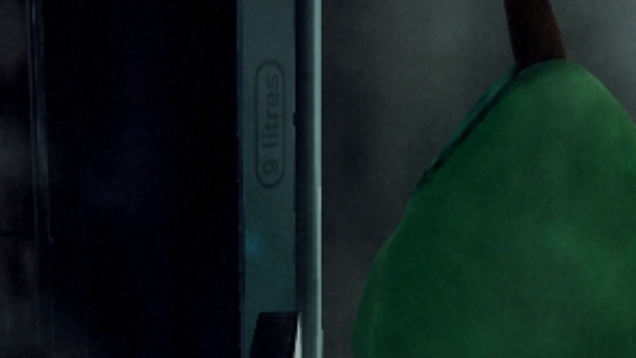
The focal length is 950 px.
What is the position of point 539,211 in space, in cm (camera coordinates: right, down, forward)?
(3.8, 0.6, 16.2)

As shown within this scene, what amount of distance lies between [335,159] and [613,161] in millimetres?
91

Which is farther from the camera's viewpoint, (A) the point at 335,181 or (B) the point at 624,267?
(A) the point at 335,181

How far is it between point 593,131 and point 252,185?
0.220ft

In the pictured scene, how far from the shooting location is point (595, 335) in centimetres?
15.9

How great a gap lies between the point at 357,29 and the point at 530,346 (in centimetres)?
10.8

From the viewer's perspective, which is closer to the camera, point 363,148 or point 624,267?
point 624,267

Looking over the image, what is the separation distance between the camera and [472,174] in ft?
0.557

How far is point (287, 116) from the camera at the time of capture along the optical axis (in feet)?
0.653

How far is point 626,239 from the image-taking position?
0.171 m

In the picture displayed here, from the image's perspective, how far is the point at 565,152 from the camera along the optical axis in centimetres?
16.4

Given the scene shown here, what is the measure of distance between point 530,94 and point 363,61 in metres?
0.076

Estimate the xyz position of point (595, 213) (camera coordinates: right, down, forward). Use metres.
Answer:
(0.049, 0.006, 0.167)

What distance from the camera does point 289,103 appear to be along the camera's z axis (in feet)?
0.654

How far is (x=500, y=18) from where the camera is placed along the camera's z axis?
21.5cm

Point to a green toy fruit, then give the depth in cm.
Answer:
[489,257], 16.1 cm

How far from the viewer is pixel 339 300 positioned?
0.249m
